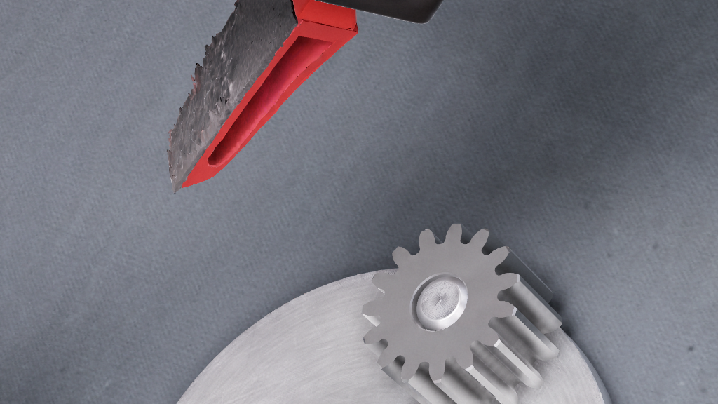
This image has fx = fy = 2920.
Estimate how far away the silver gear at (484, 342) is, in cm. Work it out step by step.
Physical size ≈ 4.4 cm
Edge pixels: (398, 267), (536, 388)
Size in pixels = √((536 − 398)² + (388 − 267)²) = 184 px
Depth = focal length × physical size / size in pixels = 2920 × 4.4 / 184 = 69.8 cm
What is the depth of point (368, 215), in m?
0.764
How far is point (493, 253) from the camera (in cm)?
69.8
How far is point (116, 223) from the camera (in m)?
0.805
